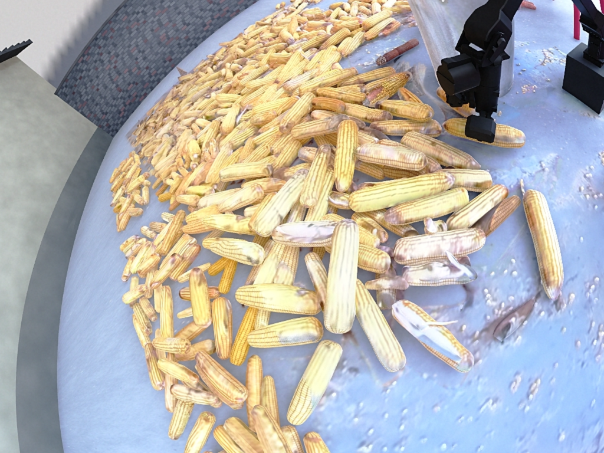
How far is the ear at (418, 213) from where the picture was taken (m)? Answer in JSON.
Answer: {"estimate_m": 0.46}
Which one is more in the foreground, the spot at (209, 191) or the spot at (286, 266)? Answer in JSON.
Answer: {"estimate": "spot at (286, 266)"}
Camera distance of the spot at (297, 338) (m)? Answer in JSON.
Answer: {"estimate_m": 0.49}
What distance is the spot at (462, 9) from the camera at (m)? Answer in JSON.
Answer: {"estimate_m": 0.34}
